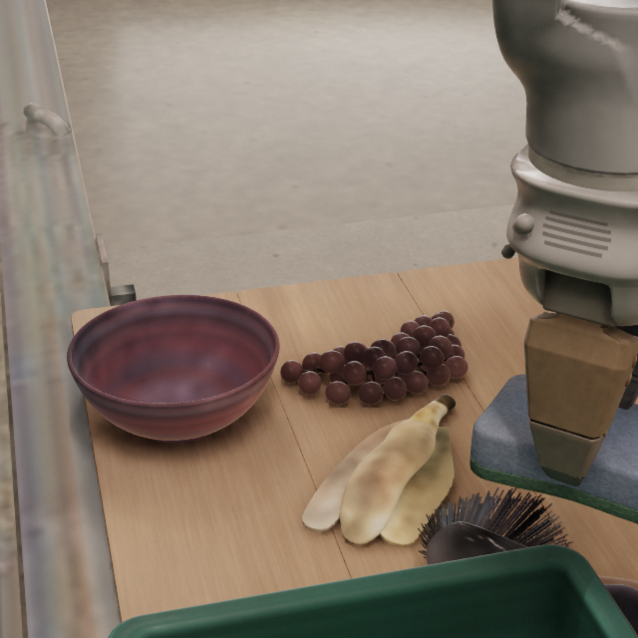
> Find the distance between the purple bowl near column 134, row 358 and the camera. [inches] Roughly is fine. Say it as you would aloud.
Thirty-nine inches.
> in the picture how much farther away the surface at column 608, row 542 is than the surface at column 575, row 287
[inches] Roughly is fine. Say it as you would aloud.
Ten inches.
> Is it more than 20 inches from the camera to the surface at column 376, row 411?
Yes.
